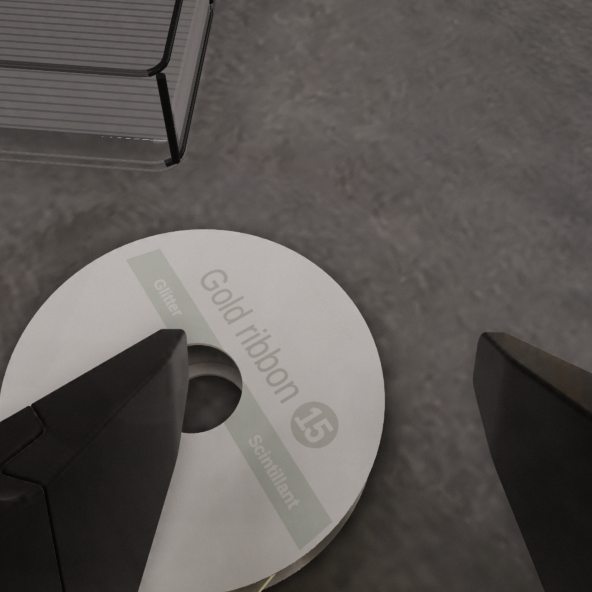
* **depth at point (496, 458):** 99 mm
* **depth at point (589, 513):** 75 mm
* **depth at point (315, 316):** 148 mm
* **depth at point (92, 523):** 69 mm
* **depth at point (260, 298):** 150 mm
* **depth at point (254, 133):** 200 mm
